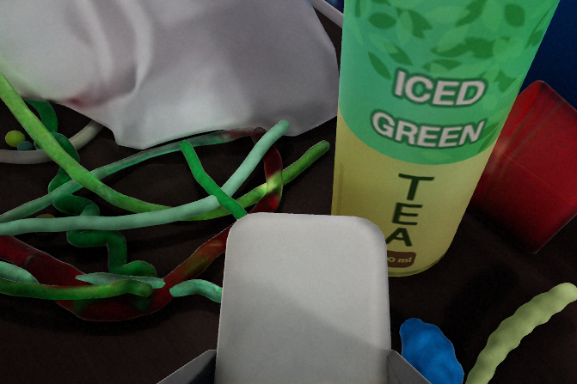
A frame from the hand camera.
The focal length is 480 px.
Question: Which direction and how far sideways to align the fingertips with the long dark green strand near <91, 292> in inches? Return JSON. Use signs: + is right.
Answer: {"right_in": -3.8}

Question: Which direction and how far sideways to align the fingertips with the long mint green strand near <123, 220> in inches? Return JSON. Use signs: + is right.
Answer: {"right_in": -3.6}

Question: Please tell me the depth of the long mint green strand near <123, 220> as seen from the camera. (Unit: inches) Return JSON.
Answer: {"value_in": 9.0}

